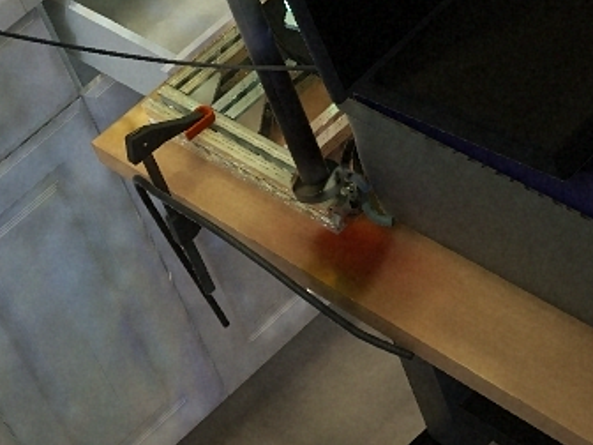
Depth-wise, the surface at (x=346, y=198) or the surface at (x=394, y=394): which comes first?
Options: the surface at (x=394, y=394) | the surface at (x=346, y=198)
the surface at (x=346, y=198)
Depth-wise, the surface at (x=297, y=166) or the surface at (x=120, y=29): which comes first?
Options: the surface at (x=120, y=29) | the surface at (x=297, y=166)
the surface at (x=297, y=166)
Depth-wise, the surface at (x=120, y=410) or the surface at (x=415, y=142): which comes first?
Options: the surface at (x=120, y=410) | the surface at (x=415, y=142)
the surface at (x=415, y=142)
Please report the distance between the lens and the cabinet door located at (x=69, y=375).
Options: 2.82 m | 4.02 m
2.82 m
